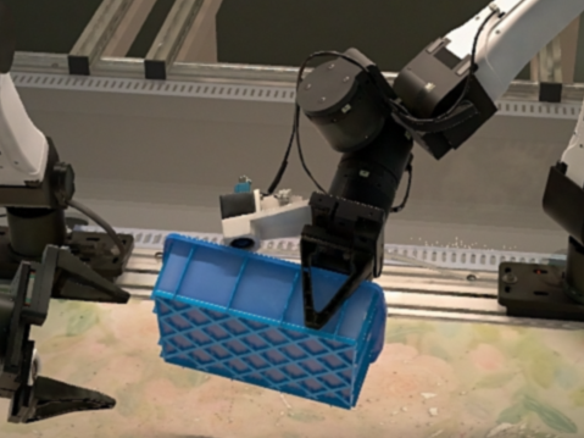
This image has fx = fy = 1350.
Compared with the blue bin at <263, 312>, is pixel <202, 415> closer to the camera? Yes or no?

no

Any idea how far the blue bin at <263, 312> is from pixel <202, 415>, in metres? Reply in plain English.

About 0.21 meters, straight-line.

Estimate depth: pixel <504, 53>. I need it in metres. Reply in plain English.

Somewhere near 1.19 meters.

